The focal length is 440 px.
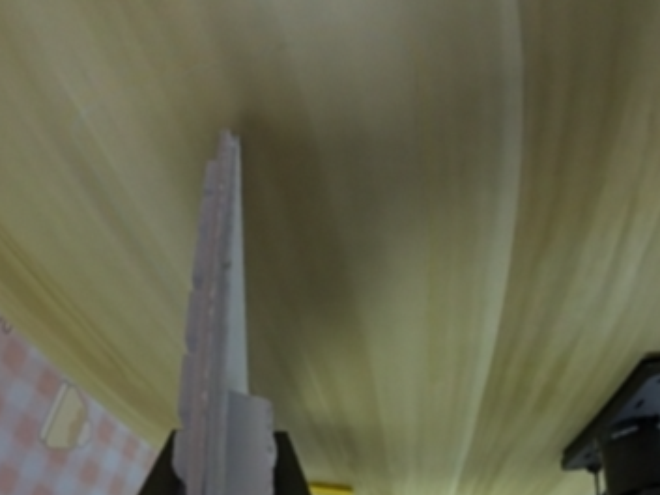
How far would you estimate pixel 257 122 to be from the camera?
0.547ft

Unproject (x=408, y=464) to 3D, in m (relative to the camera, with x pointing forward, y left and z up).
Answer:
(0.417, -0.089, -0.222)

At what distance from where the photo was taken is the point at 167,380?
31.8cm

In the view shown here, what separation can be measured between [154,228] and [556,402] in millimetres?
320

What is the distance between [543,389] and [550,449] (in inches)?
5.66

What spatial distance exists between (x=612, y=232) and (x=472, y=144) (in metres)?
0.092

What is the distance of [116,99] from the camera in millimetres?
157

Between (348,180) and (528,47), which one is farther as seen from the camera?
(348,180)

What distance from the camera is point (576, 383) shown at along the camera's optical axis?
29.0cm

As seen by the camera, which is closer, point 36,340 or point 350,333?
point 350,333

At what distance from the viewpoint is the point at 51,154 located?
0.173 metres

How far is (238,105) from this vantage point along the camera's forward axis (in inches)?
6.36

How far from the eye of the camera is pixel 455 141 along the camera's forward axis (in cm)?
16.8

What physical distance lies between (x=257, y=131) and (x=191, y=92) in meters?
0.030

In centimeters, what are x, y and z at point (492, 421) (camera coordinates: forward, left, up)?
(33.7, -14.3, -14.0)

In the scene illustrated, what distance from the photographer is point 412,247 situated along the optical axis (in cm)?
20.9

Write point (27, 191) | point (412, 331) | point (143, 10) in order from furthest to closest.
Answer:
point (412, 331) > point (27, 191) > point (143, 10)

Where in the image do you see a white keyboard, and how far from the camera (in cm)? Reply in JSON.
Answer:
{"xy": [236, 492], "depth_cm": 7.1}
